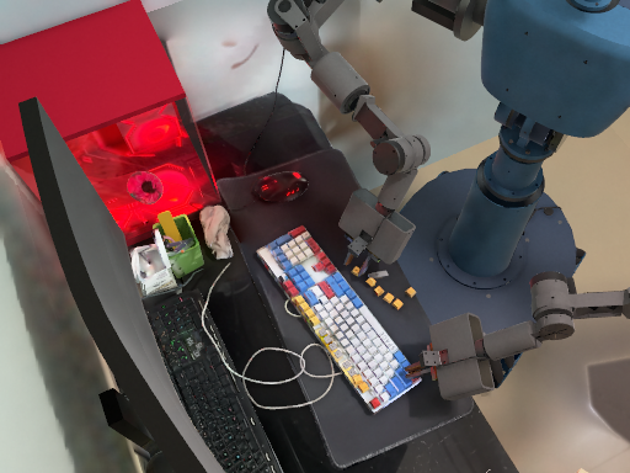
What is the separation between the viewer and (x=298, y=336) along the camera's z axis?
130.5 centimetres

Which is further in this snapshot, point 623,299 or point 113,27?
point 113,27

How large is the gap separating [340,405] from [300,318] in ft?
0.643

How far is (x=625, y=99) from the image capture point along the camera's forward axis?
1.064 meters

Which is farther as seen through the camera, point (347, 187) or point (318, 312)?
point (347, 187)

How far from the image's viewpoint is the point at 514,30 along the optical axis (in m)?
1.075

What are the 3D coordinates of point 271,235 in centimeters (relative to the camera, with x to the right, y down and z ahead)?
(-9.7, -0.1, 141.6)

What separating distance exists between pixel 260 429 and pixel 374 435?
216 millimetres

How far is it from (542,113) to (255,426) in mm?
787

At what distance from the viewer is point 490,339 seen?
3.599ft

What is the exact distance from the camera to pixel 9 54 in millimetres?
1164

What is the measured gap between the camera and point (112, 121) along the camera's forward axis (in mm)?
1091

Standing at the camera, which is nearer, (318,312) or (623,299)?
(623,299)

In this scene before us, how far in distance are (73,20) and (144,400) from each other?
82.9cm

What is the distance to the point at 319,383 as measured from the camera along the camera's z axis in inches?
49.56

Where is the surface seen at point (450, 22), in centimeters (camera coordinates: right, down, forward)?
(26.0, -40.8, 122.4)

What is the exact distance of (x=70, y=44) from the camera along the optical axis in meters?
1.171
